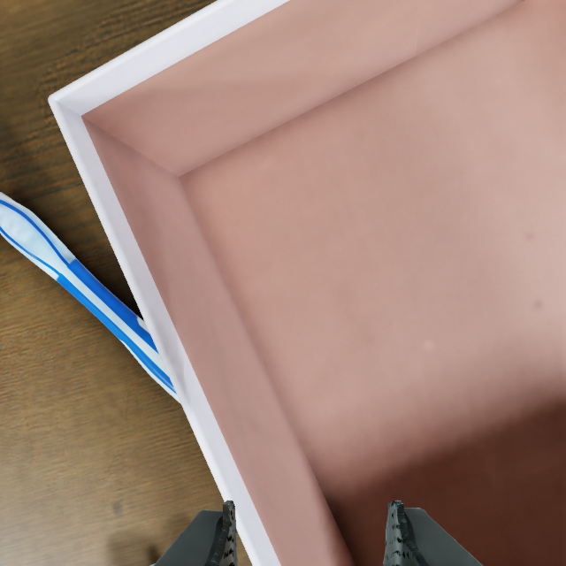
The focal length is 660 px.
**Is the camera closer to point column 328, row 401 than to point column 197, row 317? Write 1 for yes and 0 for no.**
0

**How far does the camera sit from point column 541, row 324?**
21.7 centimetres

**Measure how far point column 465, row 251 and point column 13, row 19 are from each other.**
18.8 centimetres

